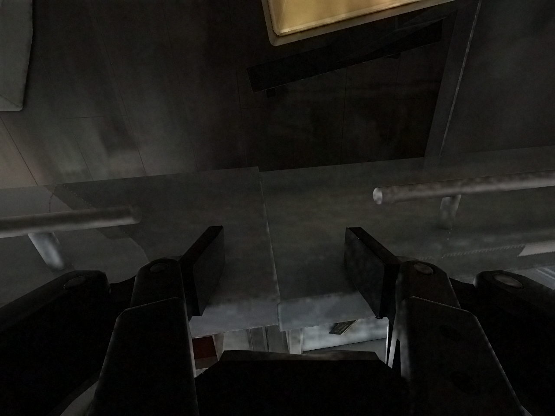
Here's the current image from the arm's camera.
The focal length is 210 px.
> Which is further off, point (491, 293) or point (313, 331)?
Point (313, 331).
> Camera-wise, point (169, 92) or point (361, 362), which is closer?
Point (361, 362).
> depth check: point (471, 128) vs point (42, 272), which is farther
Point (471, 128).
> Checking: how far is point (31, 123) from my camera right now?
723 mm.
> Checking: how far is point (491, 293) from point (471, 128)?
967 mm.
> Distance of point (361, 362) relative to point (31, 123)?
1133 mm.
